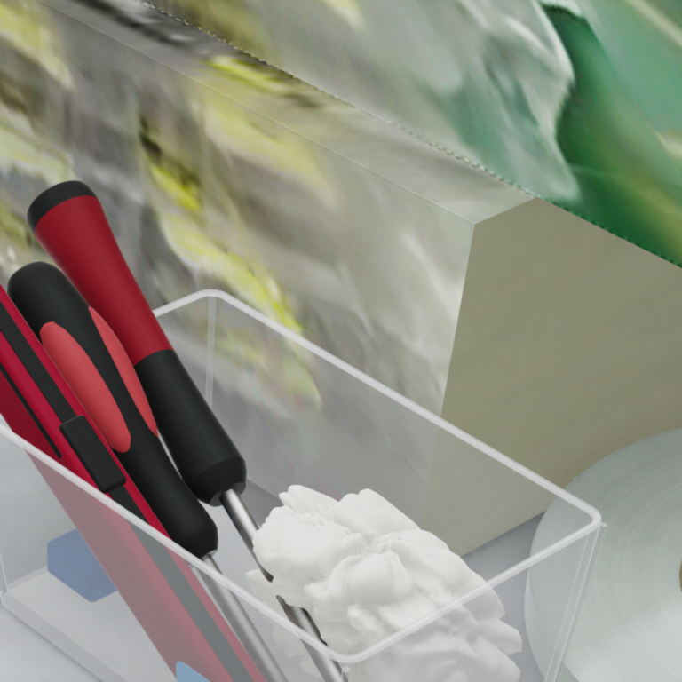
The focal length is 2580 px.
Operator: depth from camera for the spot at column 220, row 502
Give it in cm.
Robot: about 56.6 cm
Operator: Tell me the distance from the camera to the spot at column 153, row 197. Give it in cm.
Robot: about 62.8 cm
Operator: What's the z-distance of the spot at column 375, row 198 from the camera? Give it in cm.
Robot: about 56.7 cm
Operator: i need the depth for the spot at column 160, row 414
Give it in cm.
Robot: about 56.9 cm
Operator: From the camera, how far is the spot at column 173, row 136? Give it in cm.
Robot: about 61.4 cm
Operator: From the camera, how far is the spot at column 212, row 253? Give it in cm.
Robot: about 61.8 cm
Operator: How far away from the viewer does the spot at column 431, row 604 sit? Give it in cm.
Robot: about 53.8 cm
